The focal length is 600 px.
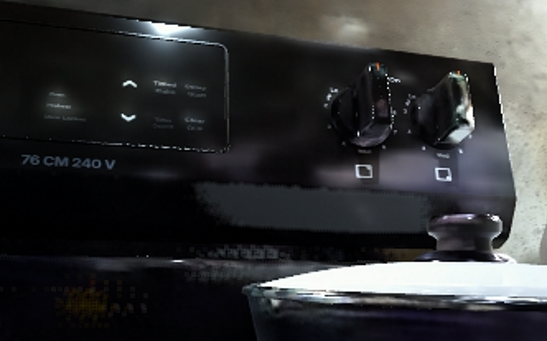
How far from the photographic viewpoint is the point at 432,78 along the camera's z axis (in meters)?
0.55

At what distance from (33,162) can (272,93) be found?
0.19m

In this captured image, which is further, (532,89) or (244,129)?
(532,89)

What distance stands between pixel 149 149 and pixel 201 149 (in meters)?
0.04

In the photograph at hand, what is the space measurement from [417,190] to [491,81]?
146mm

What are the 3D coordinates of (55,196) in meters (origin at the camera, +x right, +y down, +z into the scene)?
(-0.156, 0.020, 0.440)

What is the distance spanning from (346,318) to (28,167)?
0.917 feet

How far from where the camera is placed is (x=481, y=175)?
1.727ft

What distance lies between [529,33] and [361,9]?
0.717ft

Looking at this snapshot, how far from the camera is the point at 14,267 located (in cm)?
43.9

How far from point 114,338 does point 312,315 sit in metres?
0.23

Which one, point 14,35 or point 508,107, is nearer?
point 14,35

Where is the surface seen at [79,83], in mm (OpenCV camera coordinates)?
(-145, -65, 468)

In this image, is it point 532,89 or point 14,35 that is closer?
point 14,35

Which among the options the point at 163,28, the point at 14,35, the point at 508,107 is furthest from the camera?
the point at 508,107

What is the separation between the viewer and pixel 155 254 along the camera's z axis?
0.48 meters

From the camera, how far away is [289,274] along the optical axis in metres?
0.49

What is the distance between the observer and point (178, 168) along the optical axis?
1.510 ft

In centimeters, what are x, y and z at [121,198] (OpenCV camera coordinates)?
(-11.2, 2.1, 45.0)

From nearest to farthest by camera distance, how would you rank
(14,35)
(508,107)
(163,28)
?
(14,35)
(163,28)
(508,107)

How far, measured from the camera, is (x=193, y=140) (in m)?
0.47

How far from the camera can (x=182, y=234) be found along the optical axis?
1.546 ft

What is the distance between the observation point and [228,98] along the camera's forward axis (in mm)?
494
